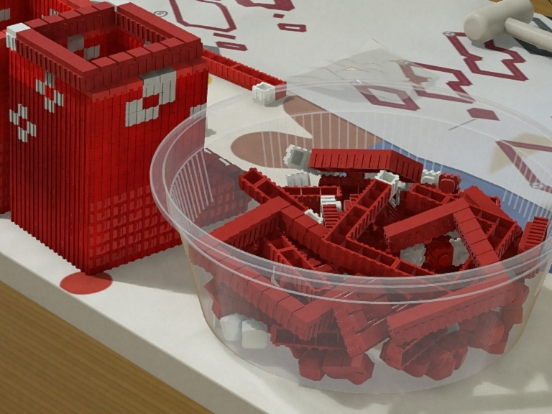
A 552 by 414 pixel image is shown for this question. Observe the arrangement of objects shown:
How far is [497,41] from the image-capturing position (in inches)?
35.35

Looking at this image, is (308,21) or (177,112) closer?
(177,112)

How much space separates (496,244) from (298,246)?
7.8 cm

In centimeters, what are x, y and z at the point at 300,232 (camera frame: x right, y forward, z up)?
(1.0, 64.3, -1.0)

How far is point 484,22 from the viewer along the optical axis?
88.0 centimetres

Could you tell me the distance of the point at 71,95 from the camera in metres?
0.65

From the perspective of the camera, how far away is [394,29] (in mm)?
910

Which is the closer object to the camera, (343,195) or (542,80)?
(343,195)

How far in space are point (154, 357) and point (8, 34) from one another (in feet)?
0.48

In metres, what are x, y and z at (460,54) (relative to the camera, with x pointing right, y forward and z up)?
(0.099, 0.881, 0.081)

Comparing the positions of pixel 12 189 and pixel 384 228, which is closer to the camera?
pixel 384 228

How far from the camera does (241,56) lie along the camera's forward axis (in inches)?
34.32

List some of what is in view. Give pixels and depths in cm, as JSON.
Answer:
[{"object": "small white plastic mallet", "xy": [521, 12], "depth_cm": 89.7}]

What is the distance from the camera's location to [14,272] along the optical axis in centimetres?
69.1

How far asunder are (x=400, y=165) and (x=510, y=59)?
0.757 feet

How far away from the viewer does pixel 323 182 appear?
0.69 metres

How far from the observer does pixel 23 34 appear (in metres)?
0.66

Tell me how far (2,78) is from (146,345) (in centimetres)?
13.6
